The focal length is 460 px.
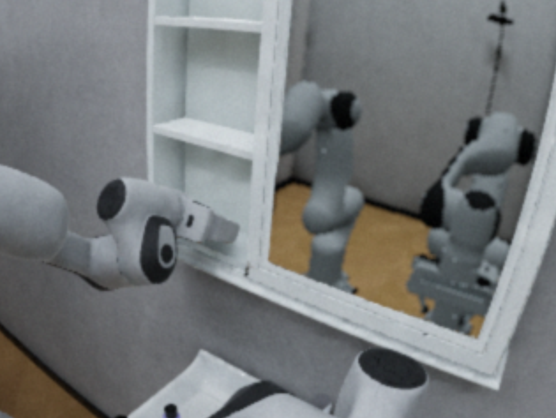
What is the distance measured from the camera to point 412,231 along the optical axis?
65.8 centimetres

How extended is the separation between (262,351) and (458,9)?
870 millimetres

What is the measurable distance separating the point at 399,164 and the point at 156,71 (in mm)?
507

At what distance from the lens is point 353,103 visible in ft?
2.12

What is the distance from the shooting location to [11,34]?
4.219ft

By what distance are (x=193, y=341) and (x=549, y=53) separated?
109.2 cm

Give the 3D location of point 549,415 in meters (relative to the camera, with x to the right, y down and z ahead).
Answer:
(0.528, 0.397, 0.728)

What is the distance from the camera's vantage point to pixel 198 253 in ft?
3.04

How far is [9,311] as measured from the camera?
2.05 metres

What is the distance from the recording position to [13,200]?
48.3 centimetres

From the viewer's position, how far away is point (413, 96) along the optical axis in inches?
23.45

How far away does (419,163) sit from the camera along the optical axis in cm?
62.1

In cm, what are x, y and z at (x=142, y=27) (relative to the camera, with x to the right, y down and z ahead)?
(-30.8, -41.5, 96.9)

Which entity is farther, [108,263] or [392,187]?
[108,263]

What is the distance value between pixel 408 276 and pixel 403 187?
0.14m

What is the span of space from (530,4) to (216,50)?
58.7cm

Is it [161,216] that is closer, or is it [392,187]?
[392,187]

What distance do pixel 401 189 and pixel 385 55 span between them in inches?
7.52

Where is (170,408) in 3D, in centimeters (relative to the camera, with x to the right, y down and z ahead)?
(-24.2, 44.3, 94.8)

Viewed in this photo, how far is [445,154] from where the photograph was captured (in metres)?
0.60
